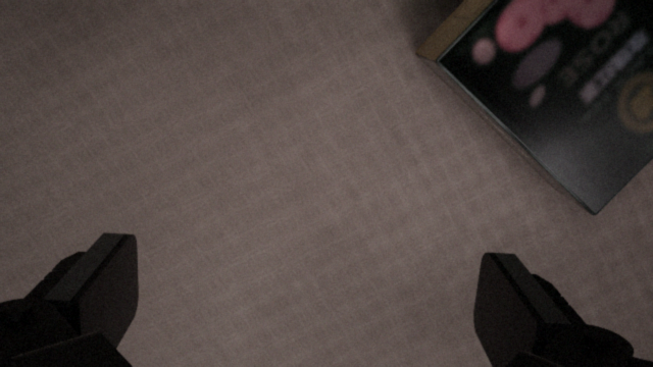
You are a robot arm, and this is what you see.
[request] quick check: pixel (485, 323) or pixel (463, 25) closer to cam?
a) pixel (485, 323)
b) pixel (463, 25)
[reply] a
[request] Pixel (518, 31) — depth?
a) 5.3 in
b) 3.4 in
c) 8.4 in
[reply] c
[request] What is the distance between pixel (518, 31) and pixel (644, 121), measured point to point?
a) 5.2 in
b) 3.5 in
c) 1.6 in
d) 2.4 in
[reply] d
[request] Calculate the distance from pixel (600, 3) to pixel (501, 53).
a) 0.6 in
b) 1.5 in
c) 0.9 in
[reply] b
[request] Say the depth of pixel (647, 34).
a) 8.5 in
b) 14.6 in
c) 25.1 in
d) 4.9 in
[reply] a
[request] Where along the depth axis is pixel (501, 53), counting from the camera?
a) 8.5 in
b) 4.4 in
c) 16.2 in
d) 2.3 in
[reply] a
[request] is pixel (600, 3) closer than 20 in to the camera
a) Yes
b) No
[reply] a
